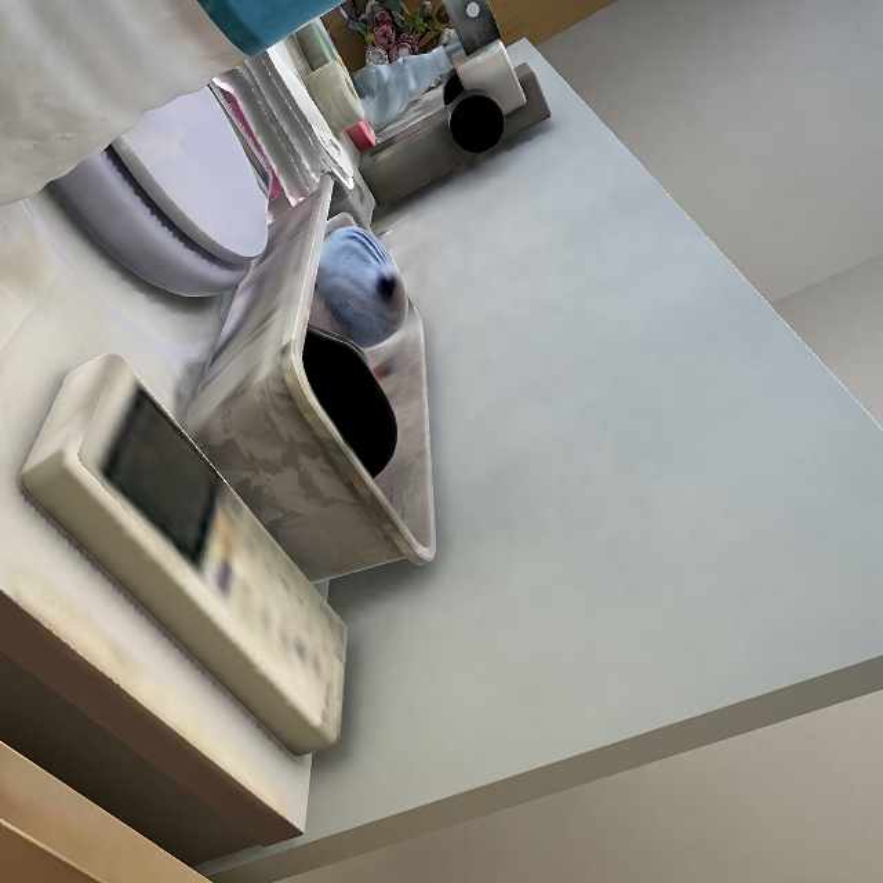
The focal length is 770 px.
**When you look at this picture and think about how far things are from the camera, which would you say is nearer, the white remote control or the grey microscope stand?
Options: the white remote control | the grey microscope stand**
the white remote control

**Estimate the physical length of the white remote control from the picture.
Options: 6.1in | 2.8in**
6.1in

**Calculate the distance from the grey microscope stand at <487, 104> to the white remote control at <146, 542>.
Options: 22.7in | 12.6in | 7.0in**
22.7in

